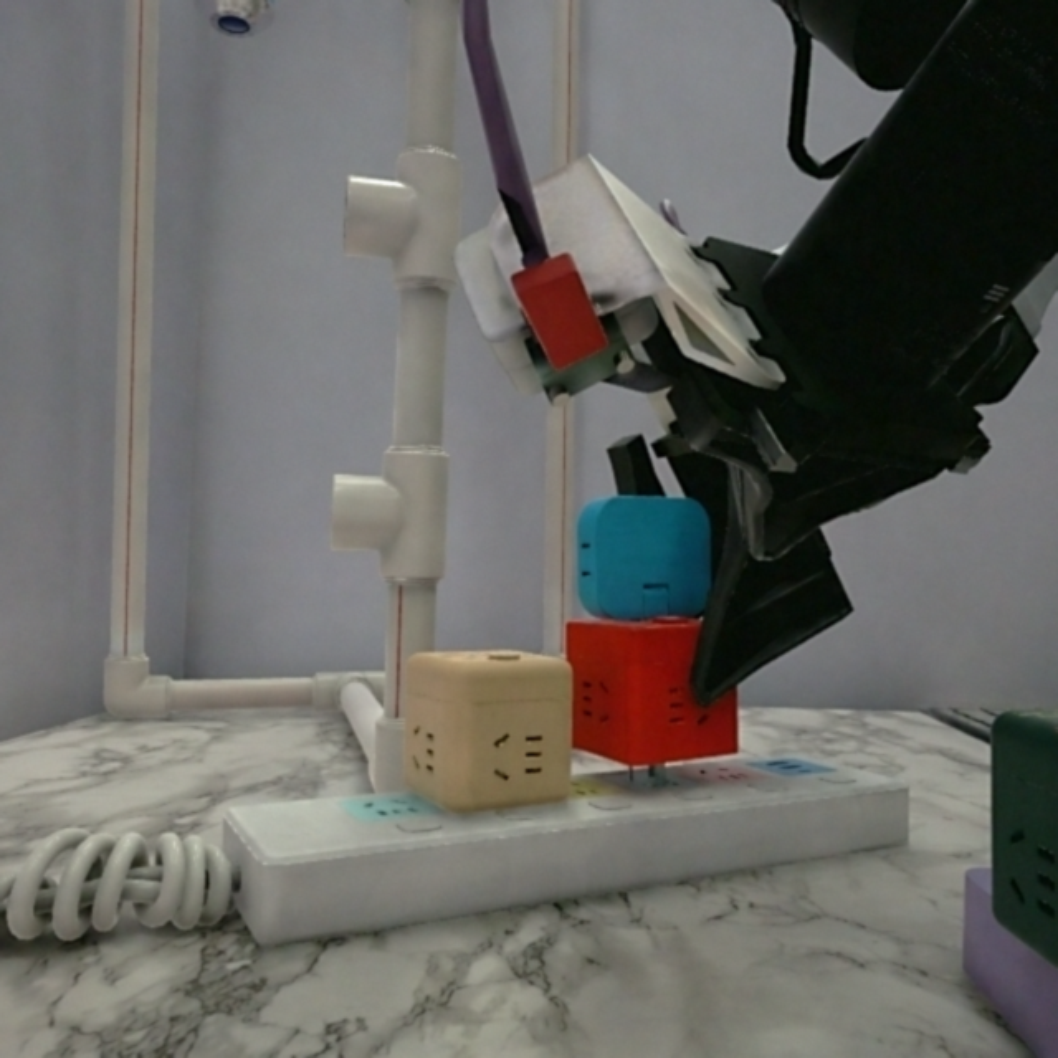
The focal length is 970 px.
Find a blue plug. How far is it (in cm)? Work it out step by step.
Pixel: (667, 569)
Edge pixels: (643, 495), (643, 619)
Size in the image = 619 - 495 = 124 px
True size: about 5.7 cm
Distance = focal length * true size / size in the image = 970 * 5.7 / 124 = 44.6 cm
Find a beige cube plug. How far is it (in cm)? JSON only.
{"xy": [468, 744], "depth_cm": 37.3}
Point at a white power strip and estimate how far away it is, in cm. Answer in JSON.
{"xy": [402, 862], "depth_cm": 33.7}
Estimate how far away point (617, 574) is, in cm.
43.4
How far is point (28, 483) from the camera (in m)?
0.730
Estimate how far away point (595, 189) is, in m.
0.240
